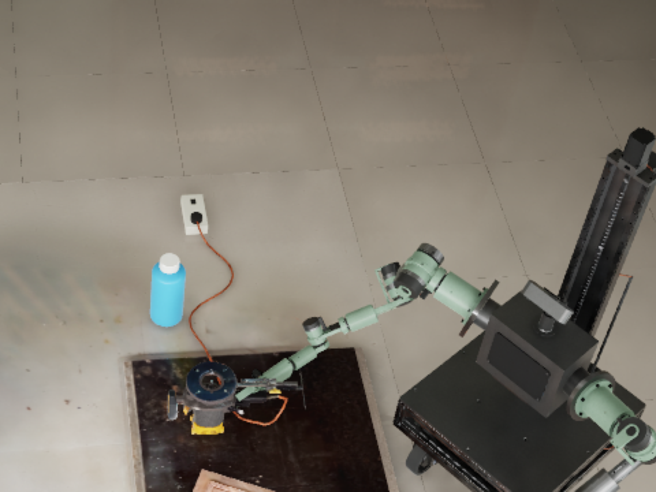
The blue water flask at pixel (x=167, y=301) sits 4.8 m from the camera.
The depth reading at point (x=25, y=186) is 5.3 m.
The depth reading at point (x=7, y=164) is 5.4 m.
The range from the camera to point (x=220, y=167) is 5.5 m.
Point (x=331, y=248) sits 5.3 m from the camera.
